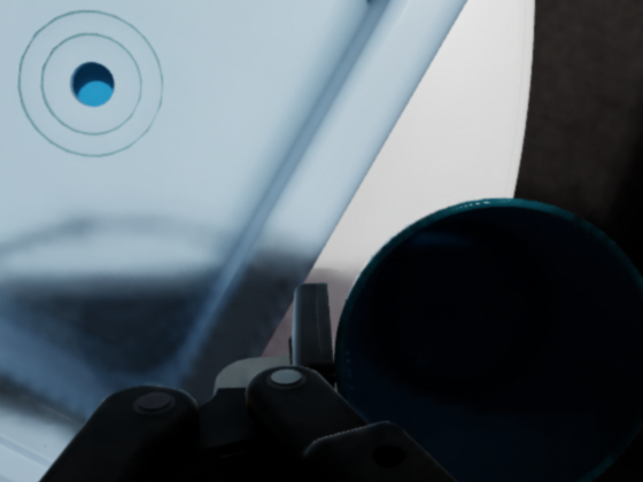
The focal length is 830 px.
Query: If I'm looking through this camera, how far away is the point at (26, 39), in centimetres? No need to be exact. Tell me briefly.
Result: Depth: 32 centimeters.
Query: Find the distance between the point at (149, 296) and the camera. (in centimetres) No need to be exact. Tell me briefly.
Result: Around 34 centimeters.
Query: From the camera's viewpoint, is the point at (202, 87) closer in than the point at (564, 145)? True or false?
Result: True
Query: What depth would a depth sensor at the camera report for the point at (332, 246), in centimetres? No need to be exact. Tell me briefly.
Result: About 38 centimeters.
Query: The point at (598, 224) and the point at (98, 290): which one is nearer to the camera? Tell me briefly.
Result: the point at (98, 290)
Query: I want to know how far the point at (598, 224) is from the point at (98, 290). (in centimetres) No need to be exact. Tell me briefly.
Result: 128 centimeters
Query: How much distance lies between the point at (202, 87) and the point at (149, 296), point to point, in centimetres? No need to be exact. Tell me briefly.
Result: Straight line: 9 centimeters.
